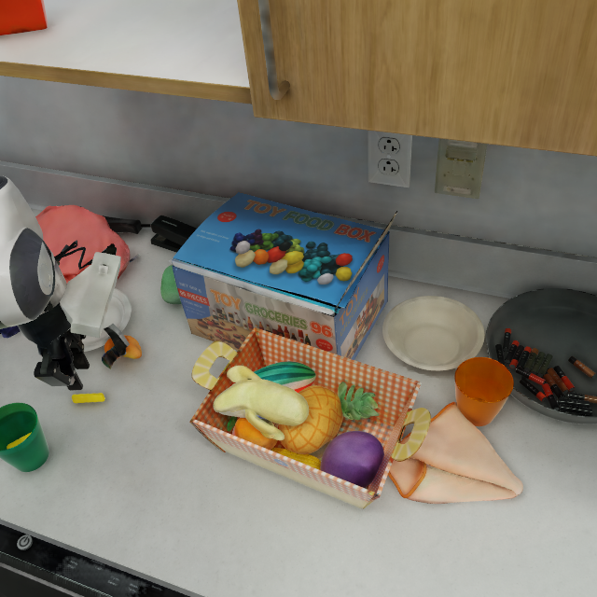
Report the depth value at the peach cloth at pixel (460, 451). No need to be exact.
about 85 cm
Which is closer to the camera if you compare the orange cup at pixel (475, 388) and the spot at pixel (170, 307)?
the orange cup at pixel (475, 388)
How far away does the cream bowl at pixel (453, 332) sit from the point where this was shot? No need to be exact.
about 103 cm
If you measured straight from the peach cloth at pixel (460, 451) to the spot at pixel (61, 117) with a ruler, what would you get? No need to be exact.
about 93 cm
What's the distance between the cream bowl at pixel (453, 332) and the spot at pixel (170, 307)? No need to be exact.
about 50 cm
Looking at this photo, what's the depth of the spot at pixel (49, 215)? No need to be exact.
about 124 cm
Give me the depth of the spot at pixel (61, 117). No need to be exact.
about 118 cm
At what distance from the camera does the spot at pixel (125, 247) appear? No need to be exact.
about 118 cm
